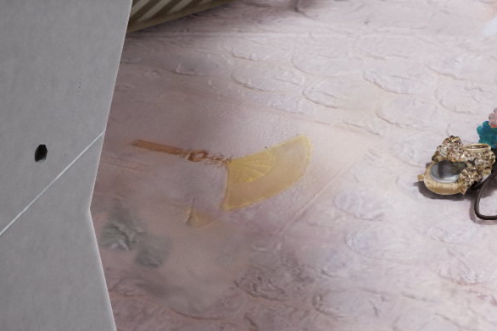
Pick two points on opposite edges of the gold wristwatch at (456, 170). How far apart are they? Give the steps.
Actual size ≈ 3.4 cm
Edge pixels: (440, 193), (475, 143)
Size in pixels = √((475 − 440)² + (193 − 143)²) = 61 px
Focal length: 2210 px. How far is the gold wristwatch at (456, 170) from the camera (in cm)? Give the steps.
Depth = focal length × actual size ÷ size in pixels = 2210 × 3.4 ÷ 61 = 123.2 cm
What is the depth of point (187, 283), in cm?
113.2
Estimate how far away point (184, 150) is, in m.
1.224
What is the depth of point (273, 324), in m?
1.099
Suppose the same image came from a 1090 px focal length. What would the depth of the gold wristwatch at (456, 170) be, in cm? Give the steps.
Depth = focal length × actual size ÷ size in pixels = 1090 × 3.4 ÷ 61 = 60.8 cm
